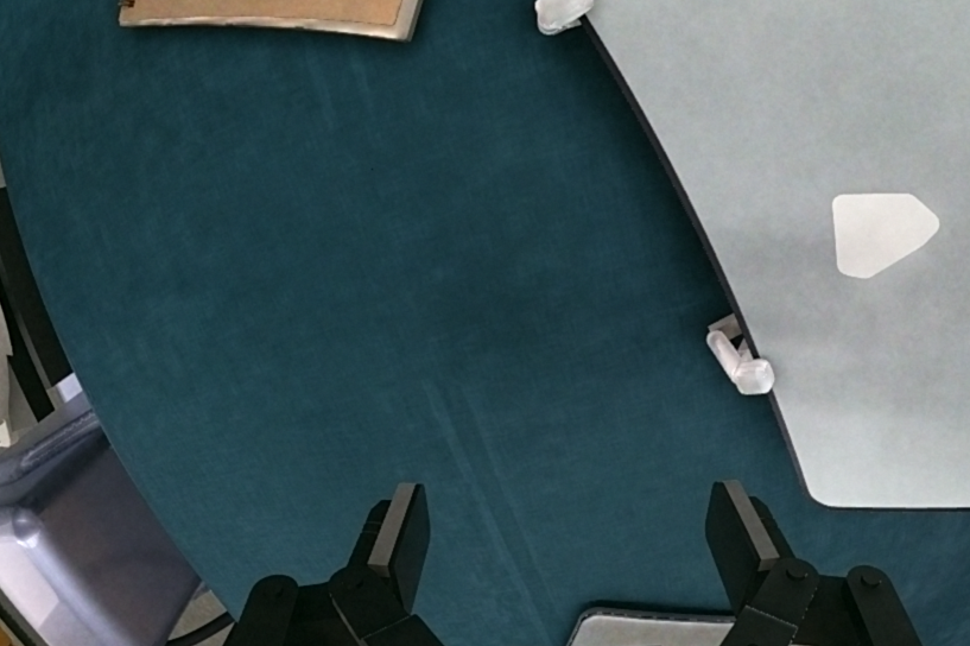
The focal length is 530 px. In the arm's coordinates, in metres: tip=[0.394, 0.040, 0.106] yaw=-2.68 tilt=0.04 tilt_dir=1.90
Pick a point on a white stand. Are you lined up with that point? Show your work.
White stand: pixel (747, 374)
Going straight down, the gripper lands at: (562, 380)
Gap right in the picture ~ 0.064 m
Gap up in the picture ~ 0.026 m
Picture right, in the arm's axes = (cos(yaw), sin(yaw)) = (cos(-2.68), sin(-2.68)) = (-0.895, -0.445)
Picture up, in the arm's axes = (-sin(yaw), cos(yaw)) = (0.445, -0.895)
Move = gap right * picture right + gap up * picture up = 0.064 * (-0.895, -0.445) + 0.026 * (0.445, -0.895) = (-0.046, -0.052) m
Target = tip + move = (0.394, 0.040) + (-0.046, -0.052) = (0.348, -0.012) m
Distance to move = sqrt((-0.046)**2 + (-0.052)**2) = 0.069 m
Lined up (within 0.02 m)? 0.069 >= 0.02, so no
